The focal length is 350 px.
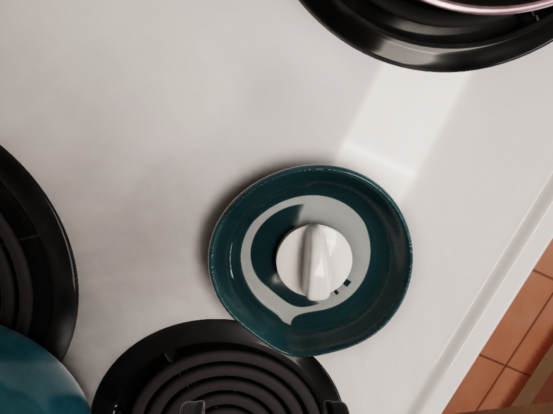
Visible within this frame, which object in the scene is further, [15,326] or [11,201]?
[15,326]

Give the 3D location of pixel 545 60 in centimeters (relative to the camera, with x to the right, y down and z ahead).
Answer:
(16.7, -9.1, 22.7)

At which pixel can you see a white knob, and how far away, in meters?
(303, 268), 0.232 meters

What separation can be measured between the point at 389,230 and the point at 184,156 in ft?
0.46

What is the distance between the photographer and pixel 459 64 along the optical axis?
222 mm

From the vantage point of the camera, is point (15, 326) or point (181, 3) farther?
point (15, 326)

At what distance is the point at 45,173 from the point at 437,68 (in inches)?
10.17

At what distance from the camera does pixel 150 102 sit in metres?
0.22

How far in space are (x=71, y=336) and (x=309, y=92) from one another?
23.6 centimetres

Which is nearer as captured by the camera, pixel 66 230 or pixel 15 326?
pixel 66 230

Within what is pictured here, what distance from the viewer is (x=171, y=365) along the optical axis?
0.827 ft

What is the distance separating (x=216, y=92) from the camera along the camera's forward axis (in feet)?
0.72

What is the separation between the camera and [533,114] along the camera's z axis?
0.23 m

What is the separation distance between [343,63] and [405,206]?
0.335ft

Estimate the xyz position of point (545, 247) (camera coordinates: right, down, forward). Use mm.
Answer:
(181, 27, 250)

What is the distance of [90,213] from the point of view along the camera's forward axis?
231 millimetres

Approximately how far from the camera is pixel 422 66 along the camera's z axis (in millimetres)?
221

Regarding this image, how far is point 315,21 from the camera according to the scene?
21.3 cm

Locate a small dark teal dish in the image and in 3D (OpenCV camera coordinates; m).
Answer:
[234,241], at (-0.028, 0.023, 0.234)
